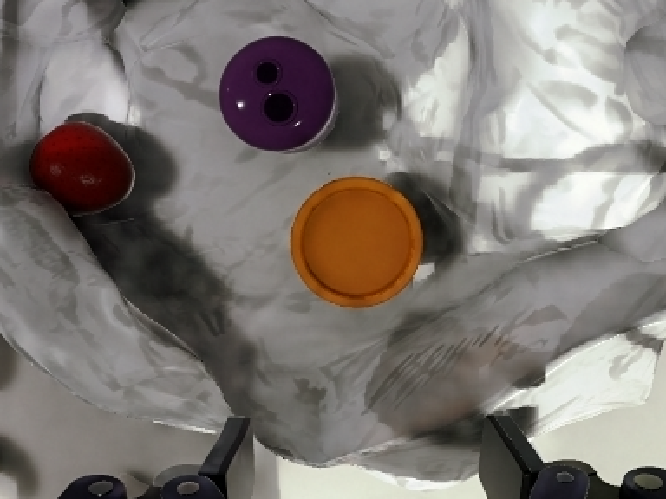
The distance between the camera and the purple container @ (x=292, y=103) comes out to 7.8 inches.
Judging by eye, pixel (x=370, y=397) is 8.7 inches from the camera.
Relative to the camera, the red toy fruit @ (x=77, y=167) sits at a depth of 8.8 inches.
From the lens, pixel (x=389, y=463) is about 8.1 inches away.
Looking through the camera, pixel (x=307, y=264) is about 8.6 inches away.
From the viewpoint of this photo, pixel (x=318, y=378) is 9.6 inches away.
Pixel (x=318, y=378) and pixel (x=281, y=108) sit about 4.6 inches from each other.
The distance from the camera to pixel (x=193, y=6) is 9.4 inches.
